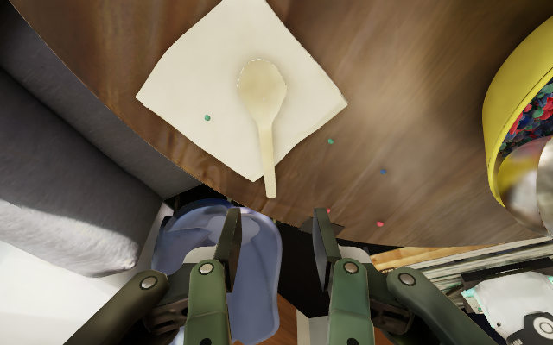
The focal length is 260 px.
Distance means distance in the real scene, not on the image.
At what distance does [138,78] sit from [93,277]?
1276 mm

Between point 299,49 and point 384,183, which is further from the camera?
point 384,183

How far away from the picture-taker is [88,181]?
101.4 cm

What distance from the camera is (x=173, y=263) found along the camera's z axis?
4.645ft

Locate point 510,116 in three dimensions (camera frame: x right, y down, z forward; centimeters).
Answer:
(13.5, -3.2, 14.7)

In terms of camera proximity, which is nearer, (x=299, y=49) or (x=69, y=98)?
(x=299, y=49)

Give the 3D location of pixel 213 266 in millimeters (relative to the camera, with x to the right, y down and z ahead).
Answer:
(-23, 35, 95)

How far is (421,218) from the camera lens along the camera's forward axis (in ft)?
0.996

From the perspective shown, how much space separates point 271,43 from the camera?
17.6 cm

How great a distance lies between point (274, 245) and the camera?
4.969 ft

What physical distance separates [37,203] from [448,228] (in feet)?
3.704

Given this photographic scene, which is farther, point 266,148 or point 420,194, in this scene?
point 420,194

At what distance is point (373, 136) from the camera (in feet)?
0.749

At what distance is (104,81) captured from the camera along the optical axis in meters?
0.199

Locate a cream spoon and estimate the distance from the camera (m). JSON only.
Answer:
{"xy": [273, 90], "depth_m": 0.196}

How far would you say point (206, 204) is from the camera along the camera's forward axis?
1.341 m

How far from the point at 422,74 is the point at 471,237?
0.250 meters

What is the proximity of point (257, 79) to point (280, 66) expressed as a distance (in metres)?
0.019
